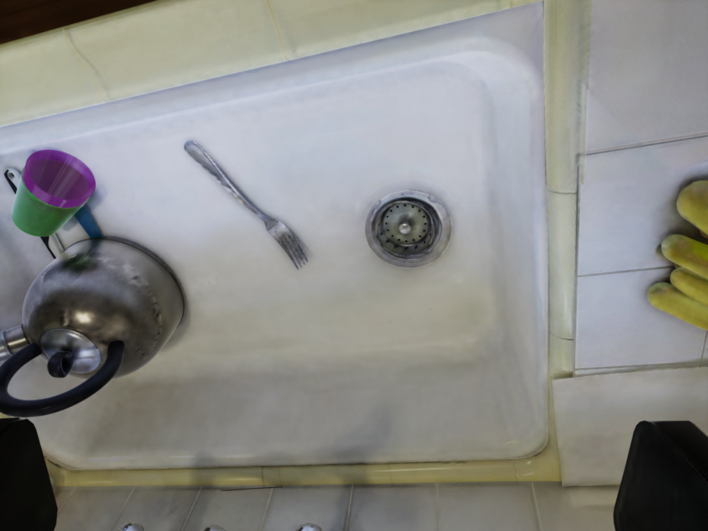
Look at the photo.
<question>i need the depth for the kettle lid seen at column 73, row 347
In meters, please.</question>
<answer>0.577</answer>
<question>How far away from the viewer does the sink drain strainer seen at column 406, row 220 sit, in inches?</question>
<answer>24.4</answer>
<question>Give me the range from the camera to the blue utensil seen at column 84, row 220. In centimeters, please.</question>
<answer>64.5</answer>
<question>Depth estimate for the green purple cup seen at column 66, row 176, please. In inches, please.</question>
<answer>24.4</answer>
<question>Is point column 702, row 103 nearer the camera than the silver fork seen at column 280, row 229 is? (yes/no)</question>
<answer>yes</answer>
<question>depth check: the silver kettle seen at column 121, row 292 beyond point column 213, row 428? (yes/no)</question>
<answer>no</answer>
